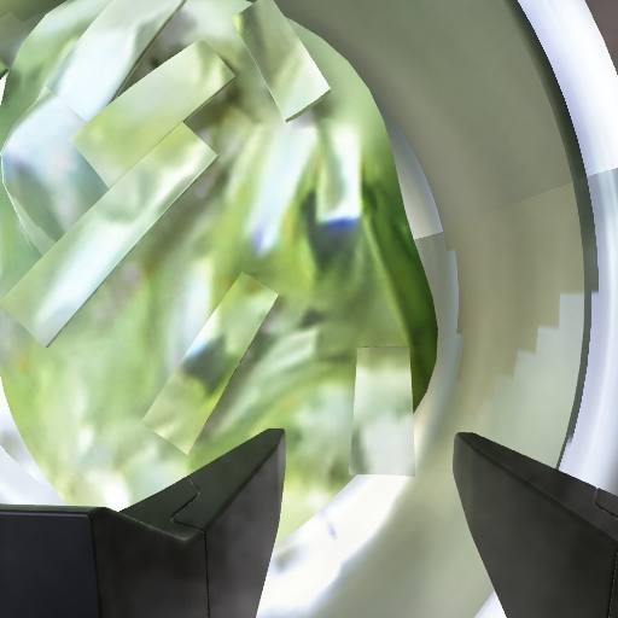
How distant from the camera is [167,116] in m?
0.165

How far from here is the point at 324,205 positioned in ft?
0.554

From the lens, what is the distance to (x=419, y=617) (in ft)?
0.478

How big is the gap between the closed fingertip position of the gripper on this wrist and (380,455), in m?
0.072

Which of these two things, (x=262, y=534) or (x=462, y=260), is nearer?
(x=262, y=534)

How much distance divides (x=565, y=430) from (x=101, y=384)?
17.0cm

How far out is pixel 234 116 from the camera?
0.580 ft

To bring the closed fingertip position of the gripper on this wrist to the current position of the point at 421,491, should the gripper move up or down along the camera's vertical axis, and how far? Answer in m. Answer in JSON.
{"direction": "down", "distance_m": 0.040}

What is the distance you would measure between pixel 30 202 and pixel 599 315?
19.3 cm

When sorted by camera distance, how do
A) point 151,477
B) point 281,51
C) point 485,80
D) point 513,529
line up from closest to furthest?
1. point 513,529
2. point 485,80
3. point 281,51
4. point 151,477

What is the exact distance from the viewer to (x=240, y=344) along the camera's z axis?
0.170m

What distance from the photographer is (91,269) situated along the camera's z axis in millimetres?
162

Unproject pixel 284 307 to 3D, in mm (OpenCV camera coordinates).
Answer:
(-10, -1, 179)

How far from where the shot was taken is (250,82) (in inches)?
7.10

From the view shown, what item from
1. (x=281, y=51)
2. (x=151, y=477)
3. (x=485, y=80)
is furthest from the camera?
(x=151, y=477)

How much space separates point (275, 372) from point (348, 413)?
3.4 cm

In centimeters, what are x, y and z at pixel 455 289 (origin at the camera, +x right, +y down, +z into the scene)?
(6.3, -0.9, 19.1)

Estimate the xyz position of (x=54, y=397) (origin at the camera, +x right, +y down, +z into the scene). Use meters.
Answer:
(-0.111, 0.039, 0.194)

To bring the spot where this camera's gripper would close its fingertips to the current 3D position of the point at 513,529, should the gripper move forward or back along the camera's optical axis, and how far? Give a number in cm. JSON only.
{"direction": "back", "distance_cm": 3.1}

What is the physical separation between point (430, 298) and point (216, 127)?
0.111 m

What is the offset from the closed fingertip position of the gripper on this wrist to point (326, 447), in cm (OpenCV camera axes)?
(-0.7, 2.3, 7.7)

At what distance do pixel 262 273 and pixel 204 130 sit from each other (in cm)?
6.3

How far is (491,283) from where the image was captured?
163mm

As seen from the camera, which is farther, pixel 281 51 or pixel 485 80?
pixel 281 51

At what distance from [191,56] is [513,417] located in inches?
6.78

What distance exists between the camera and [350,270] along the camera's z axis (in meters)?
0.170

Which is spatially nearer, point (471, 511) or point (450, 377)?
point (471, 511)
